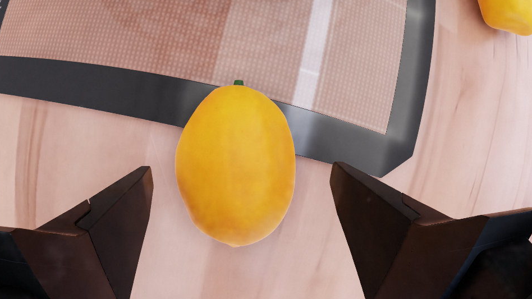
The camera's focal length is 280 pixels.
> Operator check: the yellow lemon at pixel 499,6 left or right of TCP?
right
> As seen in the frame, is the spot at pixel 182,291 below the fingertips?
yes
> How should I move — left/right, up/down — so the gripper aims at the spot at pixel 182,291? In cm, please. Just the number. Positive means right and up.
-3.3, -8.7
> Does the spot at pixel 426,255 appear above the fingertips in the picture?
no
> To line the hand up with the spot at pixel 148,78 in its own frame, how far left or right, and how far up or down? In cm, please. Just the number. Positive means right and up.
-4.6, +3.1
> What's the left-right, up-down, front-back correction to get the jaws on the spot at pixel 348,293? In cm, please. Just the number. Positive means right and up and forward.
+7.5, -9.4, +0.7
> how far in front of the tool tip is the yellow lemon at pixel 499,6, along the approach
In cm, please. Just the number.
4.3
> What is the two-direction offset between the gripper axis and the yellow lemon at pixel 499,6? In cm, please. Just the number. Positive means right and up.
+17.2, +10.3
